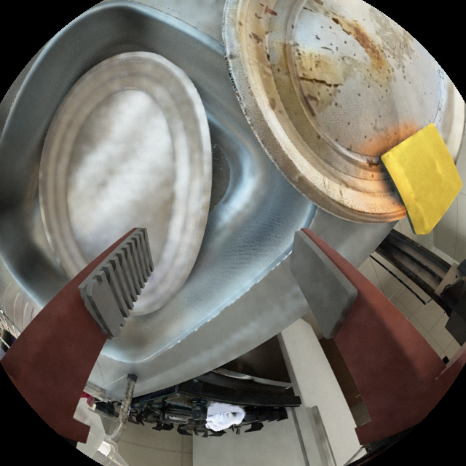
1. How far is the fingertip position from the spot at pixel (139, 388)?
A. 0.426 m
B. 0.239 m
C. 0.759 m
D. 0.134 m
A
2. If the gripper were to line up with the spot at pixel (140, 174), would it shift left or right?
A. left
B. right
A
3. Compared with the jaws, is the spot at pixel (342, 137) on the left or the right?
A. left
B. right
B
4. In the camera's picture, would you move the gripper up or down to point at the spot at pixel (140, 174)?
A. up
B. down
A
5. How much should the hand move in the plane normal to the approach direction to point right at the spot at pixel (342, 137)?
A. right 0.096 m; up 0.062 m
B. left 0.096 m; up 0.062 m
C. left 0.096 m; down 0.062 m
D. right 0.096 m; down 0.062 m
A
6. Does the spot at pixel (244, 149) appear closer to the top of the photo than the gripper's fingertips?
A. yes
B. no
A
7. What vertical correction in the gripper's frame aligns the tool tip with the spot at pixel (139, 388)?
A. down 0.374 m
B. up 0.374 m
A
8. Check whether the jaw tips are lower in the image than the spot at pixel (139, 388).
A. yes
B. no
B
